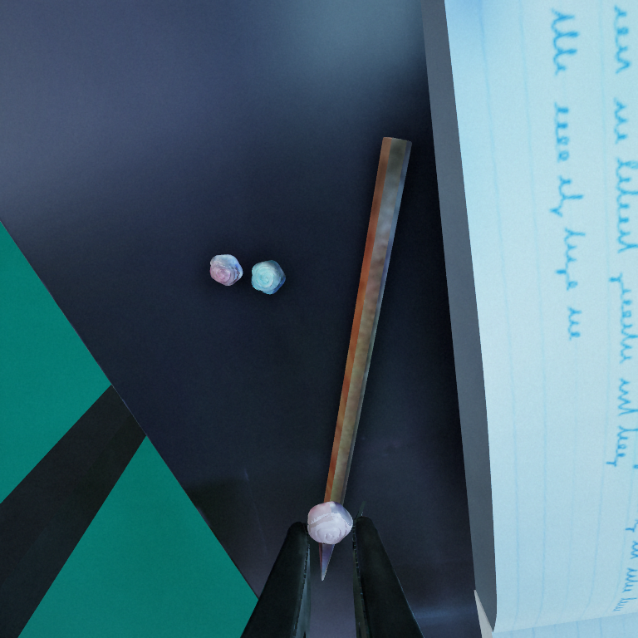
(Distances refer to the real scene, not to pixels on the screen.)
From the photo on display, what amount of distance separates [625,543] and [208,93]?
171 millimetres

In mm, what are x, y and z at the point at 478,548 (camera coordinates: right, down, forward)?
(54, 78, 130)

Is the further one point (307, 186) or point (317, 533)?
point (307, 186)

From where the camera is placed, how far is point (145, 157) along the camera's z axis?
0.364ft

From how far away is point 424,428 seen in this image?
0.484 feet

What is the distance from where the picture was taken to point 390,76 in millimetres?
102

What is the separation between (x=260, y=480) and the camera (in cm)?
16.0

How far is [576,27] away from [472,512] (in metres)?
0.13

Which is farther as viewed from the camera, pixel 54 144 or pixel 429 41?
pixel 54 144

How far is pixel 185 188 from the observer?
0.11m

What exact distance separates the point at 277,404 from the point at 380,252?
69 mm

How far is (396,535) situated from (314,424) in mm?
71

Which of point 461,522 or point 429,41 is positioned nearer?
point 429,41

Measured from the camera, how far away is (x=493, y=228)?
78 millimetres

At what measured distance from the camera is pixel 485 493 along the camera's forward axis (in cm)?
10.8

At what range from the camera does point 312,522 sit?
84 millimetres

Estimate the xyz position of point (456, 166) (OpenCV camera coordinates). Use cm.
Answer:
(2.8, -3.1, 7.8)
